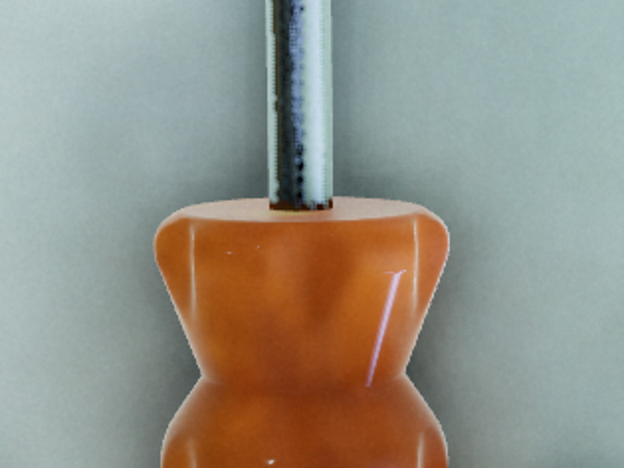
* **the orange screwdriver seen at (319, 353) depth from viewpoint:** 5.1 inches
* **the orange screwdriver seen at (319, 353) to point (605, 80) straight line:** 1.9 inches
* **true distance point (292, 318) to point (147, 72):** 1.6 inches
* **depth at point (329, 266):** 5.0 inches
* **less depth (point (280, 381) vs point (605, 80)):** point (280, 381)
